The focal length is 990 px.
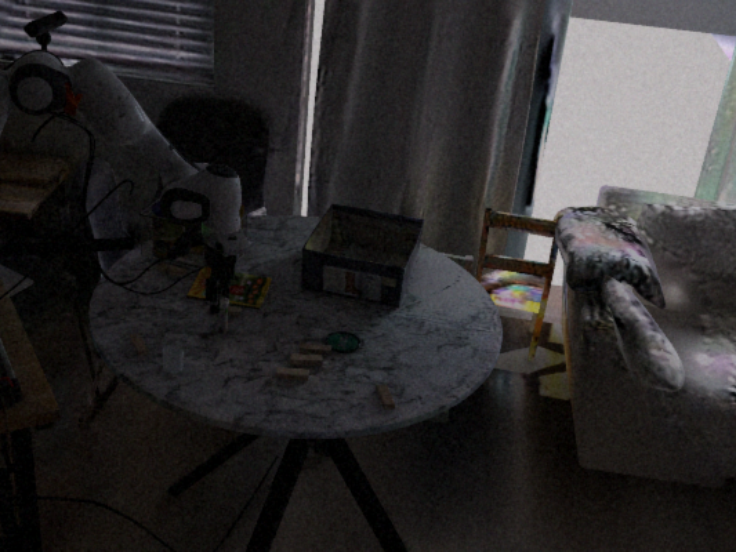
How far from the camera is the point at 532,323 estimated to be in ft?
12.876

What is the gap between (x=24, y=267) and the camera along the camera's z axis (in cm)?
316.0

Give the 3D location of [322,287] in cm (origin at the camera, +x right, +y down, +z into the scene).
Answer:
(-11.9, 3.1, 259.9)

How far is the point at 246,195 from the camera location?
12.296 ft

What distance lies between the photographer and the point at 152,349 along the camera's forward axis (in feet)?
7.575

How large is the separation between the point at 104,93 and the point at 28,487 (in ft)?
3.513

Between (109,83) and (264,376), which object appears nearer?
(109,83)

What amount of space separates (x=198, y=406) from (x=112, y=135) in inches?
23.79

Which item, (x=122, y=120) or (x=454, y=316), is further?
(x=454, y=316)

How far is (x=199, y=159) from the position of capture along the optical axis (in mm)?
3766

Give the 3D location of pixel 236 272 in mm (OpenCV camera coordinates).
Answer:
(-352, -9, 2663)

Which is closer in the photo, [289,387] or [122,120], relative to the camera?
[122,120]

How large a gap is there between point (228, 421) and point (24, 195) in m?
1.887

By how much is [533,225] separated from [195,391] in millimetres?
1686

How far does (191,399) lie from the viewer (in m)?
2.157

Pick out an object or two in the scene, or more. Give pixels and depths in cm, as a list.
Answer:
- dark box [374, 267]: 253.6 cm
- cup [171, 356]: 220.9 cm

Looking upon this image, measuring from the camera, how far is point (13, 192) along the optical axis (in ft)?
11.881

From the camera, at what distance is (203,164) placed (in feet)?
8.815
